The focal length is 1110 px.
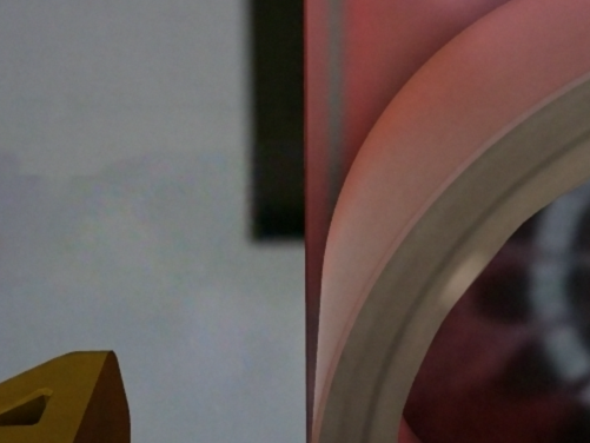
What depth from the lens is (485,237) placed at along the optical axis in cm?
9.3

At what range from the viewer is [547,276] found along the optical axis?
146 mm

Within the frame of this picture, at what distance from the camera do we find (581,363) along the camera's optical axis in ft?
0.491

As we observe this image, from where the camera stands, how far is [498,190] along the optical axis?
0.301 feet

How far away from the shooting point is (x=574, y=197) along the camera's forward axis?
142 millimetres

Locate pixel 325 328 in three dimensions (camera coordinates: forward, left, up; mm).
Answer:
(112, -3, -11)

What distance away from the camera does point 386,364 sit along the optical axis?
0.097m

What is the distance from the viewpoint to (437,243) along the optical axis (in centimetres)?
9.3

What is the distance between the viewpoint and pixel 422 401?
15.2 cm

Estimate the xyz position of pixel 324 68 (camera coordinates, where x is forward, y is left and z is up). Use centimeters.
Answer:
(13.9, -0.4, 1.9)

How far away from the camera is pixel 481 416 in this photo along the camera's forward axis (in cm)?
15.3
